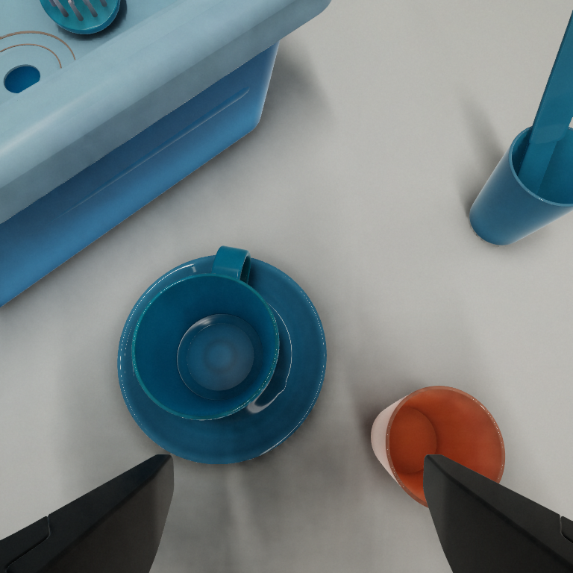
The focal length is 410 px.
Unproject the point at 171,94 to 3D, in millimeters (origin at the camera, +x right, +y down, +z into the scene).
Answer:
(-41, -68, 147)

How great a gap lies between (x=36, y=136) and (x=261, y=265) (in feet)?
0.362

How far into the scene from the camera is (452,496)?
0.088 meters

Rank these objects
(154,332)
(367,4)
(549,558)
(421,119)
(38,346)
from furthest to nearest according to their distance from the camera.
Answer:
(367,4), (421,119), (38,346), (154,332), (549,558)

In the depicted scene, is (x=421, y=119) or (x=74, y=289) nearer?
(x=74, y=289)

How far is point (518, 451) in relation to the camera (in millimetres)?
193

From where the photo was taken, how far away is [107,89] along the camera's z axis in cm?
13.3

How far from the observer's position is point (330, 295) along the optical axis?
0.216 m

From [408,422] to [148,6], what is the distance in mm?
252

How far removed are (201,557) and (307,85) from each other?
0.851ft

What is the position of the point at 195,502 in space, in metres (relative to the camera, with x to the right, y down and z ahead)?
(-0.041, 0.097, 0.187)

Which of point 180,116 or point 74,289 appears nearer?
point 180,116

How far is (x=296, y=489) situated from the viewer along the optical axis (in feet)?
0.618

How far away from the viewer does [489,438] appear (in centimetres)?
15.0

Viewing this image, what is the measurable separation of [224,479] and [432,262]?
15.0cm

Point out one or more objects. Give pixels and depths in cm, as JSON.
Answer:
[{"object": "blue container", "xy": [235, 350], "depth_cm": 20.1}]

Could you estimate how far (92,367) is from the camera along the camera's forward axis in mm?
205

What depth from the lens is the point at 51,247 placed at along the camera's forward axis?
197 millimetres
